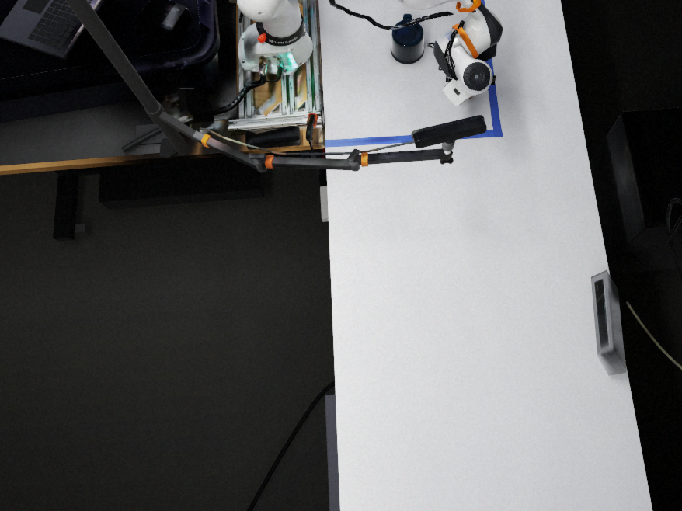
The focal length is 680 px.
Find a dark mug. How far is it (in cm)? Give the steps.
Location: (408, 36)
Edge pixels: (391, 44), (424, 42)
Apparent size = √((424 - 391)² + (44 - 42)²) = 33 px
Physical size ≈ 9.6 cm
Depth = focal length × physical size / apparent size = 680 × 9.6 / 33 = 197.8 cm
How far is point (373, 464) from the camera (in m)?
1.706
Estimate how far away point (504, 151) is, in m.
1.974
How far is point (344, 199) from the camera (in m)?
1.941
